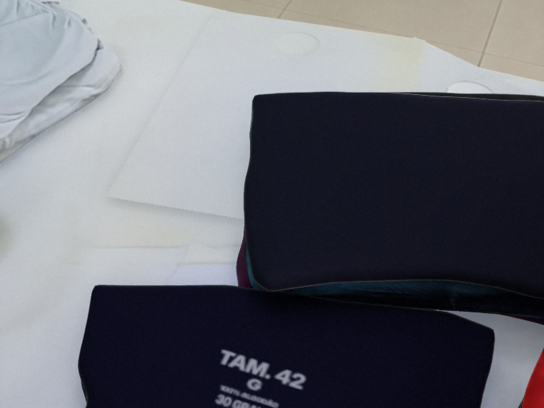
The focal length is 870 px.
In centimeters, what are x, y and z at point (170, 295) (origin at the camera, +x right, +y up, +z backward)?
(-6.3, -5.7, -53.6)

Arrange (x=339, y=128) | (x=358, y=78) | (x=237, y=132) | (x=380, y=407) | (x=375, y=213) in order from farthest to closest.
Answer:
(x=358, y=78), (x=237, y=132), (x=339, y=128), (x=375, y=213), (x=380, y=407)

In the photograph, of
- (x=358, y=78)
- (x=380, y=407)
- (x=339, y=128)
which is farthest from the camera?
(x=358, y=78)

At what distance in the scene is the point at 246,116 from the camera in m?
0.726

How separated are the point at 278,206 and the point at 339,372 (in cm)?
11.8

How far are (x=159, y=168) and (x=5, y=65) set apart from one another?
0.503 feet

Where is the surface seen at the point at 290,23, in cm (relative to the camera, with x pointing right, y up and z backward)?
(1.8, 17.7, -84.8)

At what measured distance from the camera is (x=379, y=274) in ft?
1.718

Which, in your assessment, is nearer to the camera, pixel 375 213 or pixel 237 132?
pixel 375 213

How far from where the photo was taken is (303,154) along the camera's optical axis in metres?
0.596

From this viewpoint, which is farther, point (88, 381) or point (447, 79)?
point (447, 79)

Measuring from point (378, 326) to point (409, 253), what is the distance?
0.048 meters

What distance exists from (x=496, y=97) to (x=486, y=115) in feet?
0.201

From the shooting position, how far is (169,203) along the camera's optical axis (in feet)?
2.091

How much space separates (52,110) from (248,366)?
306 millimetres

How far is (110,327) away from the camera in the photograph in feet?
1.685

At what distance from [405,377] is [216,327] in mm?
115

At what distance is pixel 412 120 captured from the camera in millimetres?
629

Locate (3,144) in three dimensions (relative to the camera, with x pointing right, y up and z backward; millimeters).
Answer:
(-204, 45, -658)

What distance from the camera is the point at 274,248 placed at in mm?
532

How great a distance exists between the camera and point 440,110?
0.641 meters

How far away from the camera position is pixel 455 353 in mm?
512
